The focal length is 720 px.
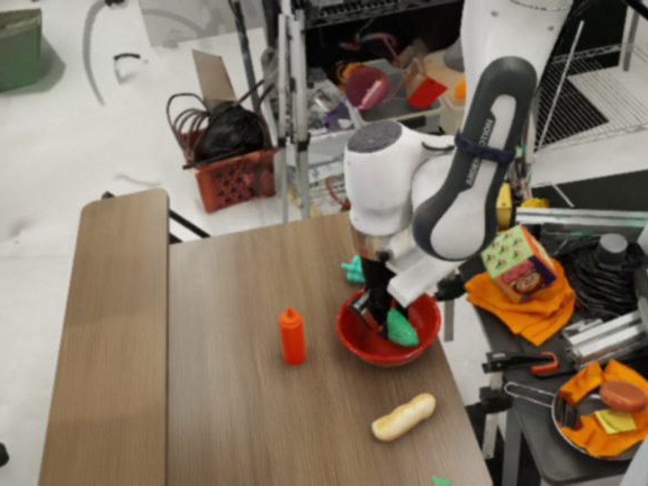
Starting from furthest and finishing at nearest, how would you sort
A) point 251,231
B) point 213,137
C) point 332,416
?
point 213,137 → point 251,231 → point 332,416

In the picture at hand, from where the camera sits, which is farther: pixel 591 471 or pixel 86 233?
pixel 86 233

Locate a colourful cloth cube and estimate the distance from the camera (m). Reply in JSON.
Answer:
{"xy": [516, 278], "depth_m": 1.085}

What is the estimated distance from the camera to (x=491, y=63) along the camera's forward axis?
0.737 meters

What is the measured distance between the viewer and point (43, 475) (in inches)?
34.48

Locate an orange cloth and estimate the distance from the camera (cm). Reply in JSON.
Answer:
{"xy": [585, 428], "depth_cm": 94.7}

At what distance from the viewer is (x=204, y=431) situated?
1049mm

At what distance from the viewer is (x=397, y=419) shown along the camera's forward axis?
0.992 meters

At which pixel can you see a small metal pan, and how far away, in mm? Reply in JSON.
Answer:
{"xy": [556, 401], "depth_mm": 981}

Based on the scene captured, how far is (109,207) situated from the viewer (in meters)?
1.270

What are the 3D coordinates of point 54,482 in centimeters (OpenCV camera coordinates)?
(-31.7, 28.2, 86.6)

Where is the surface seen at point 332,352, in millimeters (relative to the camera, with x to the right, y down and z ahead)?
(13, 172, 1131)

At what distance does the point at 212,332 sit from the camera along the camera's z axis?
1.194 m

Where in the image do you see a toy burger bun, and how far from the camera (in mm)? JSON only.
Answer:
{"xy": [611, 392], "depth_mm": 942}

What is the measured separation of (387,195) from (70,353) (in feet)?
1.629

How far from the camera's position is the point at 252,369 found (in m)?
1.125

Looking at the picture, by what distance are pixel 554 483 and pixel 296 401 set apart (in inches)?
14.82

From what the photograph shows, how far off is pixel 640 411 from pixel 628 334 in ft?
0.412

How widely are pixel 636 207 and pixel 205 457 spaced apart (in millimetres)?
867

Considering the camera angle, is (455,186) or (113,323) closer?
(455,186)

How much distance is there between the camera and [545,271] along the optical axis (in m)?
1.084

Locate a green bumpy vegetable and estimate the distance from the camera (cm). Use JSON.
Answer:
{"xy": [398, 331], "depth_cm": 108.2}
